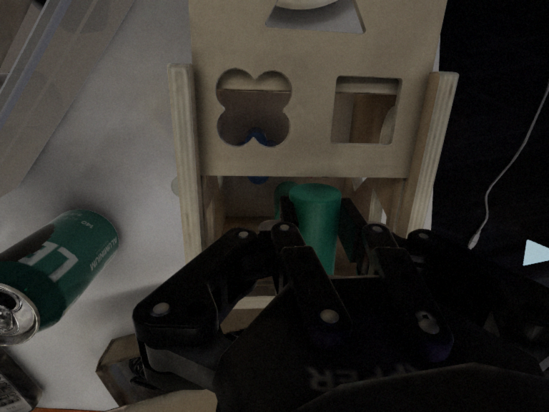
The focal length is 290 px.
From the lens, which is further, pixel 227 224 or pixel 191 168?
pixel 227 224

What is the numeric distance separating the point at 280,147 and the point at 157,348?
0.368 feet

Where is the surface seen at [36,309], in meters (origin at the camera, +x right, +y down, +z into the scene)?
(-0.162, 0.070, 0.196)

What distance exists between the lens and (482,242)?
1.233 m

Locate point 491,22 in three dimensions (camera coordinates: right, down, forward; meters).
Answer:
(0.702, -0.593, 0.934)

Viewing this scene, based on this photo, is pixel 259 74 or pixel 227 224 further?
pixel 227 224

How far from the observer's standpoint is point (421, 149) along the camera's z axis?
156mm

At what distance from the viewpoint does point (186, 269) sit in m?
0.098

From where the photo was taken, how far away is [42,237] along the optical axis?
0.765ft

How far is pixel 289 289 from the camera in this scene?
0.314 feet

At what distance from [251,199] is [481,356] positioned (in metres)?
0.236

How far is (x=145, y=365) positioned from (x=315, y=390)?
2.08 inches

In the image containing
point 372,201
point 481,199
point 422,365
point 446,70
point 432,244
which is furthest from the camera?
point 481,199

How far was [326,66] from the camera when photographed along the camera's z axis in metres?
0.146

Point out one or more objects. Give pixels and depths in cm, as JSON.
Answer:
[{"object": "green soda can", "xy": [78, 242], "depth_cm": 24.8}]

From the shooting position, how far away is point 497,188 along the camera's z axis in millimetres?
1146

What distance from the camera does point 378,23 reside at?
14.0 cm

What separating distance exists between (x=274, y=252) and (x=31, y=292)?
0.186 m
